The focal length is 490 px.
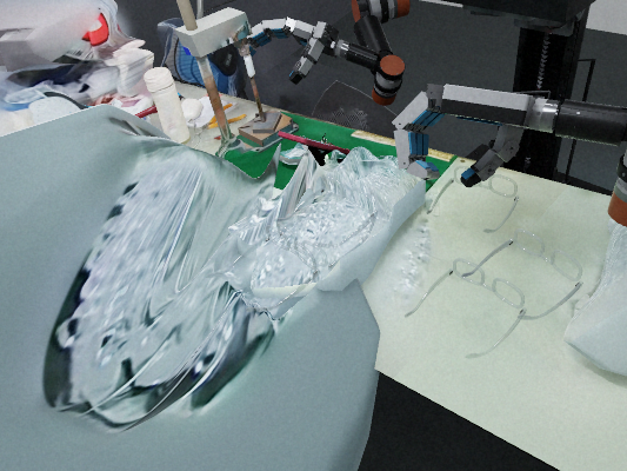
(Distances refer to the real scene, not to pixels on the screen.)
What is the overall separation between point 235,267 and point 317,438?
0.355 meters

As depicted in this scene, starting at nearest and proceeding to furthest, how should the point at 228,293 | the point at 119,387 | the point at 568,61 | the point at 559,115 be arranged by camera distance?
1. the point at 559,115
2. the point at 119,387
3. the point at 228,293
4. the point at 568,61

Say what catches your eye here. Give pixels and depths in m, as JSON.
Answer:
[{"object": "metal stand", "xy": [208, 34], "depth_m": 1.023}]

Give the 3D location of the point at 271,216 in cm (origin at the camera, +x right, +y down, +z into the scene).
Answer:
(-8.1, -3.7, 94.8)

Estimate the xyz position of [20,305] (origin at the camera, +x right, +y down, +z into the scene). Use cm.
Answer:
(-45.6, 10.9, 79.1)

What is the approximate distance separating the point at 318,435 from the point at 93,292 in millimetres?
462

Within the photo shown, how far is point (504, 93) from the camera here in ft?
2.038

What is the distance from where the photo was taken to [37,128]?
1056mm

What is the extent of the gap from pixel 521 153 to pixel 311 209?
811 mm

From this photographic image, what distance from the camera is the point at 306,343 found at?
29.06 inches

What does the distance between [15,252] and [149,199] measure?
9.04 inches

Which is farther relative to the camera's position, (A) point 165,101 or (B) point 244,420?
(A) point 165,101

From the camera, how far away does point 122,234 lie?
2.945 ft

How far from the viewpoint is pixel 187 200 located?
0.955m

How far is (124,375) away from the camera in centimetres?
78.5

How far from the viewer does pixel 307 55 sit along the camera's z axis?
4.048 feet

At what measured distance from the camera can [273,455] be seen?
2.014 ft

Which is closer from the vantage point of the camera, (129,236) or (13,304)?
(13,304)
